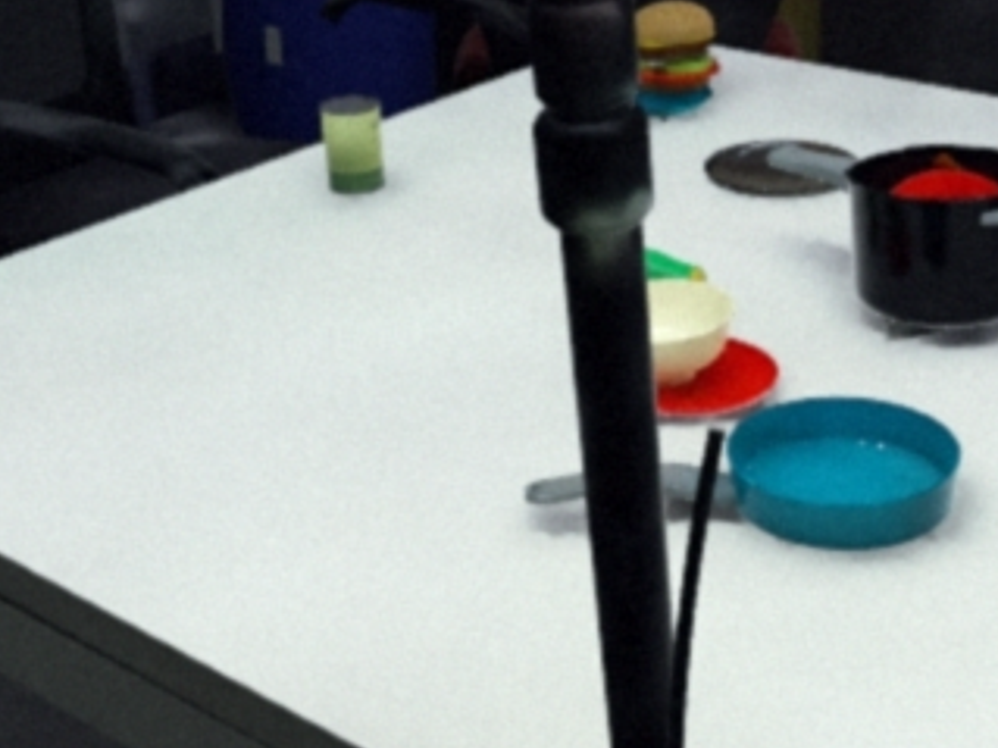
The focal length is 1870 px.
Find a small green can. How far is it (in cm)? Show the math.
Position in the image: (358, 139)
Endpoints: (348, 97), (359, 193)
Span in pixels = √((359 − 348)² + (193 − 97)²) = 97 px
Physical span ≈ 6.9 cm
Distance = focal length × physical span / span in pixels = 1870 × 6.9 / 97 = 133.0 cm
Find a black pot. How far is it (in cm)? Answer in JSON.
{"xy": [943, 258], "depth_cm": 104.7}
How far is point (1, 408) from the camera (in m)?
1.048
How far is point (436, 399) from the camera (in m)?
1.036
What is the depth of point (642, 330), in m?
0.544
